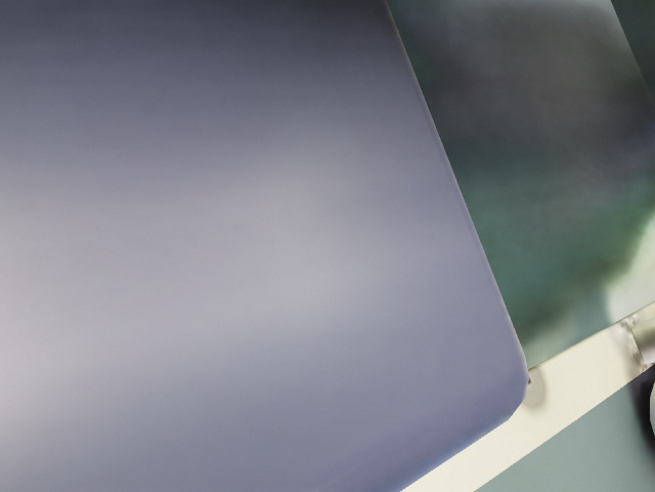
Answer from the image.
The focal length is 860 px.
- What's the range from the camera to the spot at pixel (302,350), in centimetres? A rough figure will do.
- 13 centimetres
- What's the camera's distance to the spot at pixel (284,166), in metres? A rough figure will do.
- 0.14 metres
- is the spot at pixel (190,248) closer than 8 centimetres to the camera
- no
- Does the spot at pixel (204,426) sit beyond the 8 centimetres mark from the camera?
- yes
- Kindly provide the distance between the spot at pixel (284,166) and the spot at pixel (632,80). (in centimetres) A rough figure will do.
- 85 centimetres
